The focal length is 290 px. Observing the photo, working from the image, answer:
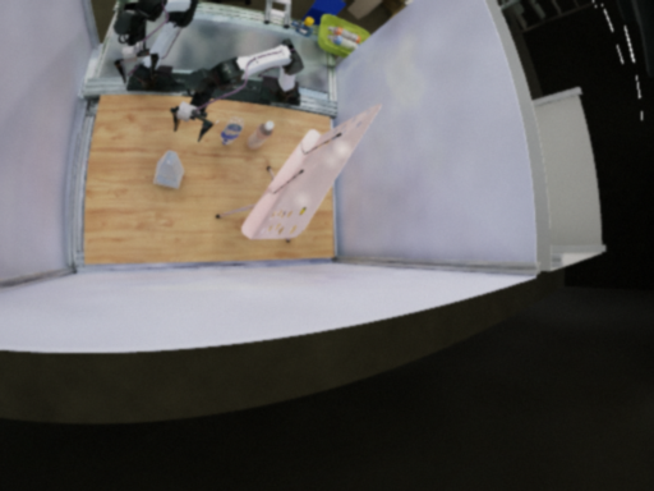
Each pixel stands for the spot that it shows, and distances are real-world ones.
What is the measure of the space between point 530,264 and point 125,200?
1339mm

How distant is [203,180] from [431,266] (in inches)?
36.10

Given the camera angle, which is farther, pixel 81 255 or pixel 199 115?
pixel 81 255

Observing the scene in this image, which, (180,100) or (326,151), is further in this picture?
(180,100)

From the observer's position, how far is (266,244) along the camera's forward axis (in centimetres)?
122.2

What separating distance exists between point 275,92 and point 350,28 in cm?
72.1

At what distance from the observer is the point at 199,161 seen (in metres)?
1.08

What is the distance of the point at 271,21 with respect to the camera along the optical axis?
1220mm

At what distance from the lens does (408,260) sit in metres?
0.97

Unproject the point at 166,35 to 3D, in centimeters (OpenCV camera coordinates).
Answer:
(-58.8, -77.1, 76.1)

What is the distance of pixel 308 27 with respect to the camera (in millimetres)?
1288

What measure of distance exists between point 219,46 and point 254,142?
0.57 m

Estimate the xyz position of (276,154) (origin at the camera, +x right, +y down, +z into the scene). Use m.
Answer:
(-0.225, -0.408, 1.247)

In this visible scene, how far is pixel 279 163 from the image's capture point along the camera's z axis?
4.111 feet

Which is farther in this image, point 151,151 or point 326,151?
point 151,151

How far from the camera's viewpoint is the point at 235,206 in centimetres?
116.0

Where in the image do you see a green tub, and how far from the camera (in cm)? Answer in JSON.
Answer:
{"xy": [334, 22], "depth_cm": 135.6}

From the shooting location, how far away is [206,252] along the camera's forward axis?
1.10 m
